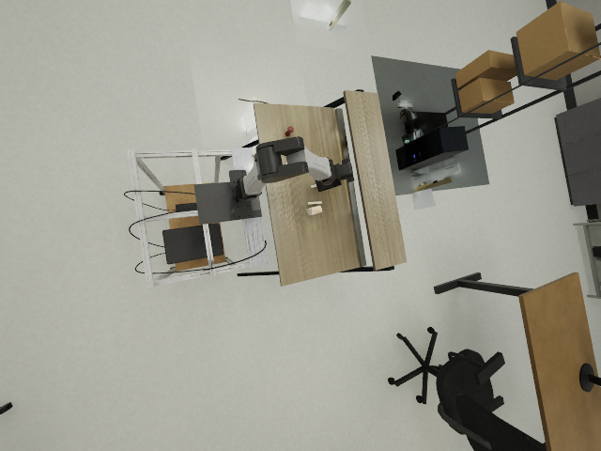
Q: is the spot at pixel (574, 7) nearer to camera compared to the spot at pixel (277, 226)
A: No
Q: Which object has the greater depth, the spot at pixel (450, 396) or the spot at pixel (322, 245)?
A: The spot at pixel (450, 396)
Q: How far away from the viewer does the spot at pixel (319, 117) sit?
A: 112.6 cm
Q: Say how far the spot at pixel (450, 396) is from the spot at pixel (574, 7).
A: 245.8 cm
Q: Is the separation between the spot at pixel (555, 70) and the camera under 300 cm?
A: Yes
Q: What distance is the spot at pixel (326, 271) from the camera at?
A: 107.2 cm
